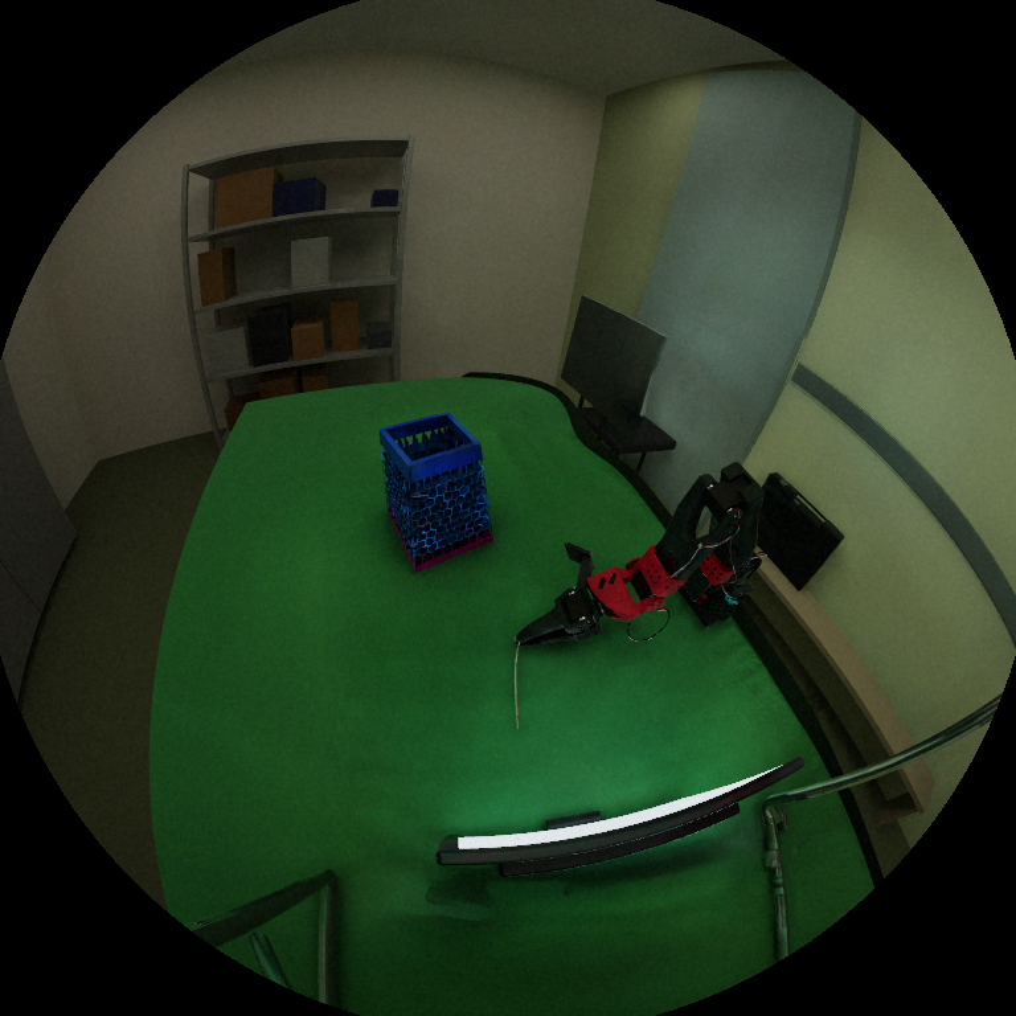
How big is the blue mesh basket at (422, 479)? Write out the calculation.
Physical span ≈ 19.8 cm
Edges: (426, 416), (445, 560)
Apparent span = √((445 − 426)² + (560 − 416)²) = 145 px
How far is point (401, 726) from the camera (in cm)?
32.1
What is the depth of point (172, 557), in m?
1.195
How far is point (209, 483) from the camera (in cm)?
55.6
